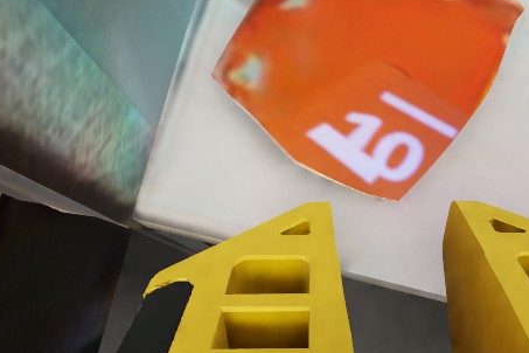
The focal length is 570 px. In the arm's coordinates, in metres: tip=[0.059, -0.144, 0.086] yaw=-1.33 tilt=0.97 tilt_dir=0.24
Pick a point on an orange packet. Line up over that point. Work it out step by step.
Orange packet: at (376, 112)
Spot straight below the gripper: (364, 244)
Gap right in the picture ≈ 0.005 m
Gap up in the picture ≈ 0.036 m
Picture right, in the arm's axes = (cos(yaw), sin(yaw)) = (cos(-1.33), sin(-1.33)) = (0.238, -0.971)
Picture up, in the arm's axes = (-sin(yaw), cos(yaw)) = (0.971, 0.238)
Move = gap right × picture right + gap up × picture up = 0.005 × (0.238, -0.971) + 0.036 × (0.971, 0.238) = (0.036, 0.004) m
New position = tip + move = (0.059, -0.144) + (0.036, 0.004) = (0.095, -0.140) m
Distance to move = √(0.036² + 0.004²) = 0.036 m
Lined up already (within 0.02 m)? 0.036 ≥ 0.02, so no
